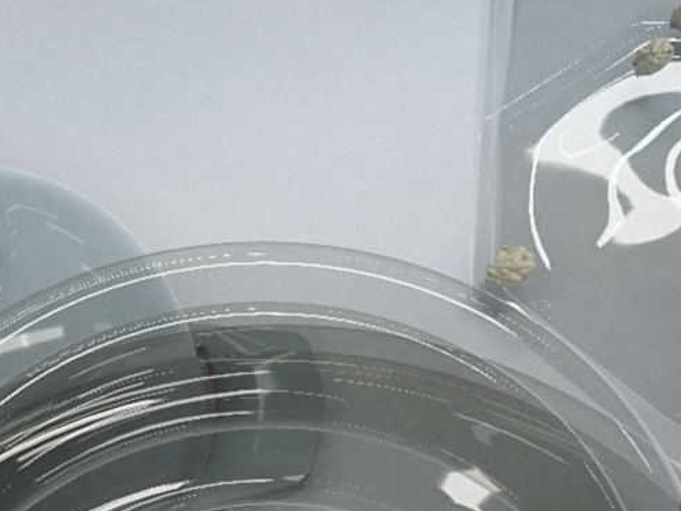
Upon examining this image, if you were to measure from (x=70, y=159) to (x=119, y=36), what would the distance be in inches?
1.47

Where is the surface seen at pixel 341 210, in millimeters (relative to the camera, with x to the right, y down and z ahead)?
(0, -9, 316)

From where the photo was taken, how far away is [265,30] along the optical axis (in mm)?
351

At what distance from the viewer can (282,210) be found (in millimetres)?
316

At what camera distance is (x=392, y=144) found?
327mm

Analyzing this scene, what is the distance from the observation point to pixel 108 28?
0.352 metres

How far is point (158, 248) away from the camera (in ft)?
1.016

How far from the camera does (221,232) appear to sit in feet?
1.024

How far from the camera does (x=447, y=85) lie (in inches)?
13.34

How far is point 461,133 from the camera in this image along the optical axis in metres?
0.329

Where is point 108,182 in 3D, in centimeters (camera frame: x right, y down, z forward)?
(-4.5, -1.4, 32.1)

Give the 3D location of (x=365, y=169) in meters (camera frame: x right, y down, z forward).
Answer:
(0.005, -0.017, 0.323)

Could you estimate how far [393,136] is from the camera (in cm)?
32.9
